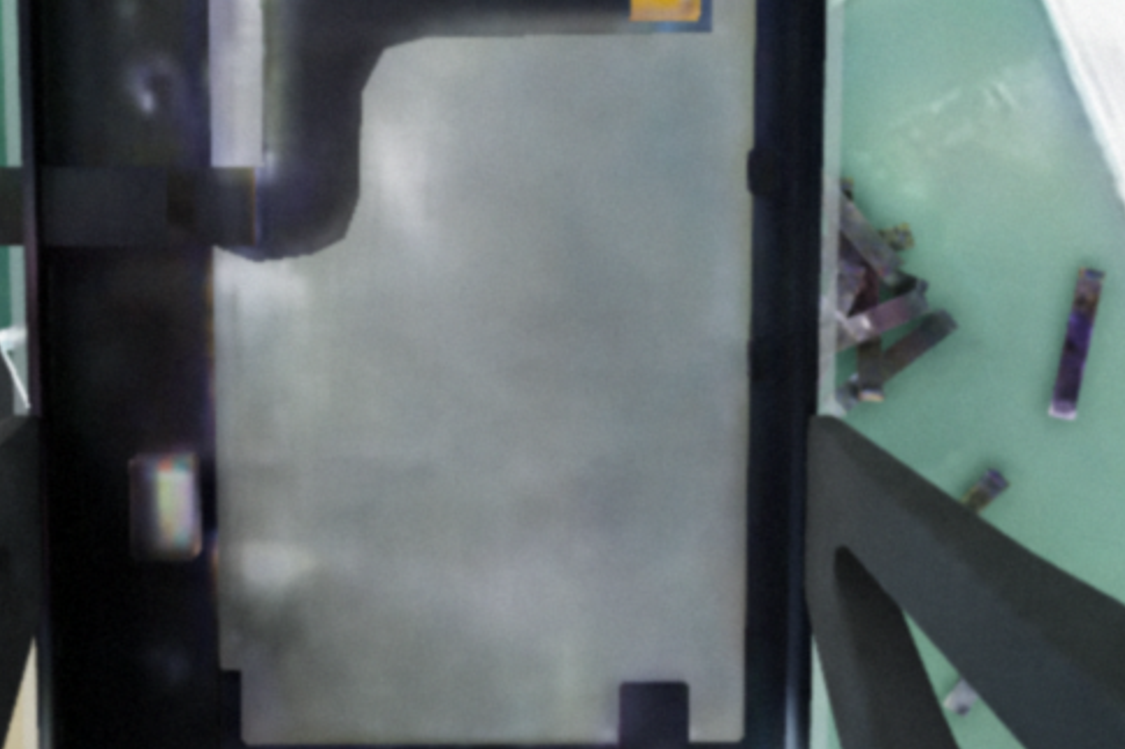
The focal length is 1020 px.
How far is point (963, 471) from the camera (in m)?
0.298
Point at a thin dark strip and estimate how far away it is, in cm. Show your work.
Pixel: (1065, 381)
Endpoints: (1061, 417), (1093, 269)
Apparent span = √((1093 − 1061)² + (417 − 269)²) = 151 px
Physical span ≈ 4.3 cm
Distance from the camera = focal length × physical span / apparent span = 1020 × 4.3 / 151 = 29.0 cm
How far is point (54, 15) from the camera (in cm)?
11.7
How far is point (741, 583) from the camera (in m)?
0.122
